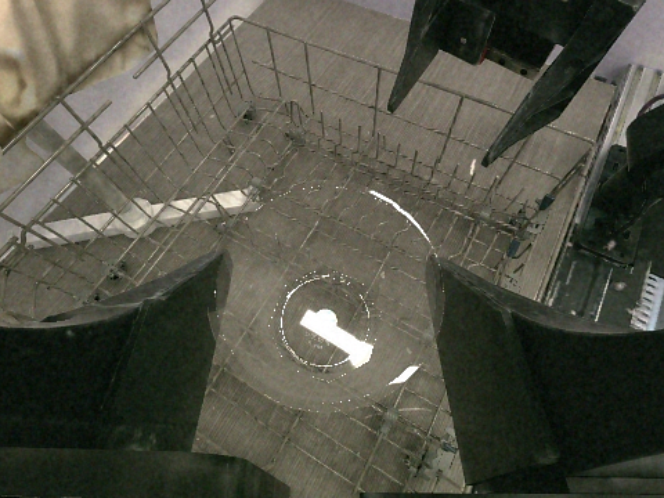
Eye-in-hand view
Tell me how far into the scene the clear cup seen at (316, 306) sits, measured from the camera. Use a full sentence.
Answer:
From the lens, the clear cup seen at (316, 306) is about 208 mm away.
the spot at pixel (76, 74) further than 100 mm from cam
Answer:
Yes.
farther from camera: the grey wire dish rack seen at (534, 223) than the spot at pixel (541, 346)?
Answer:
Yes.
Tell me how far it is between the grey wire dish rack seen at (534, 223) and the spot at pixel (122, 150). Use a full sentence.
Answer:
The Euclidean distance from the grey wire dish rack seen at (534, 223) to the spot at pixel (122, 150) measures 655 mm.
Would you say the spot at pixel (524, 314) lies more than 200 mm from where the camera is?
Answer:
No.
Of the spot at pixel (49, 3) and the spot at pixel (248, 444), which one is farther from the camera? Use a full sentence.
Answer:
Between the spot at pixel (248, 444) and the spot at pixel (49, 3), the object deeper in the scene is the spot at pixel (248, 444).
